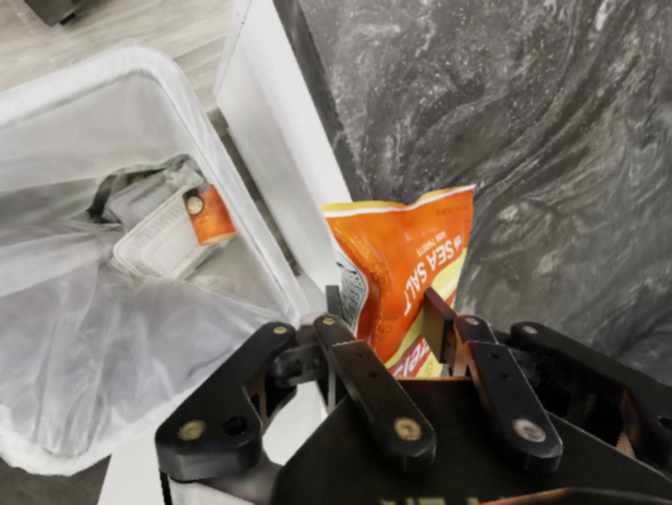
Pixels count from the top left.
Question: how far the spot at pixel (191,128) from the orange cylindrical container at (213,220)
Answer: 29.5 centimeters

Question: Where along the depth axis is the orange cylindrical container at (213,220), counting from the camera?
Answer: 59.2 centimeters

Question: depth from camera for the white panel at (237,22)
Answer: 36.7 centimeters

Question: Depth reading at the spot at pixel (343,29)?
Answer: 20.3 centimeters

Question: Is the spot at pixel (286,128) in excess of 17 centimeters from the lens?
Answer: yes

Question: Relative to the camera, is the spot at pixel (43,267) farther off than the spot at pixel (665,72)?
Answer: yes

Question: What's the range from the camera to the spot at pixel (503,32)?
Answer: 25.0 centimeters

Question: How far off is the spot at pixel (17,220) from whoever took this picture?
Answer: 47.3 centimeters

